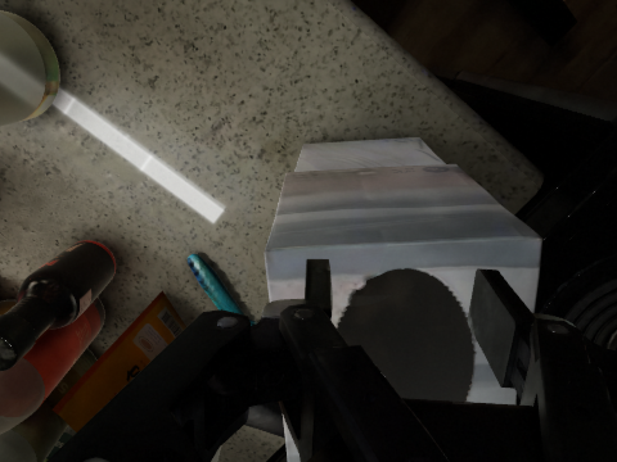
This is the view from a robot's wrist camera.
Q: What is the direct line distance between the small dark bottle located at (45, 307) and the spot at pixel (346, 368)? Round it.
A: 36 cm
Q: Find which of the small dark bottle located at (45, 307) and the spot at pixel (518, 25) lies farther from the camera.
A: the spot at pixel (518, 25)
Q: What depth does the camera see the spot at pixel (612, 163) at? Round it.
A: 39 cm
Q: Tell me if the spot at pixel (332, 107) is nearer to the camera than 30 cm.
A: nope
